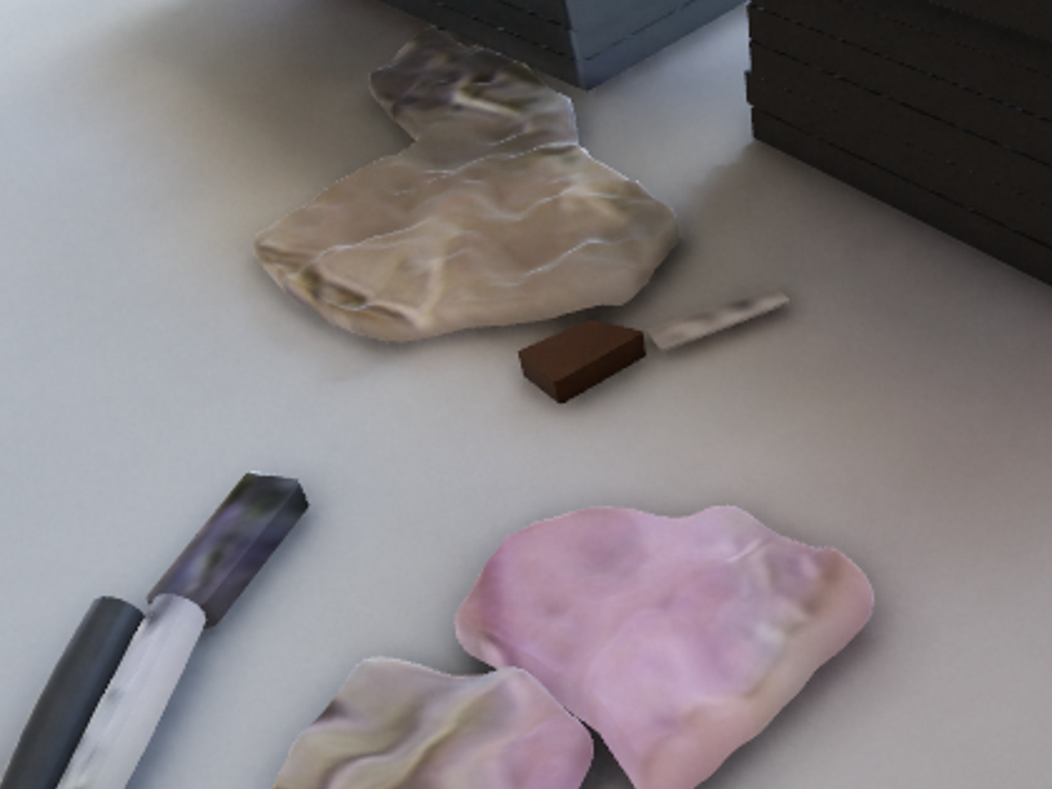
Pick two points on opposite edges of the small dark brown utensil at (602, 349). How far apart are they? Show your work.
Real size ≈ 4.9 cm
Edge pixels: (531, 381), (643, 331)
Apparent size = √((643 - 531)² + (381 - 331)²) = 123 px
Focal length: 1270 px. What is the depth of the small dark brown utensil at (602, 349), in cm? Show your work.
Depth = focal length × real size / apparent size = 1270 × 4.9 / 123 = 50.6 cm
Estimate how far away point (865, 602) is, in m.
0.387
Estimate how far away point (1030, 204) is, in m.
0.491
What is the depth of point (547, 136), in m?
0.646
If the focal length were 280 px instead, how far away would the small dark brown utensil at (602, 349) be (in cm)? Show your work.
Depth = focal length × real size / apparent size = 280 × 4.9 / 123 = 11.2 cm
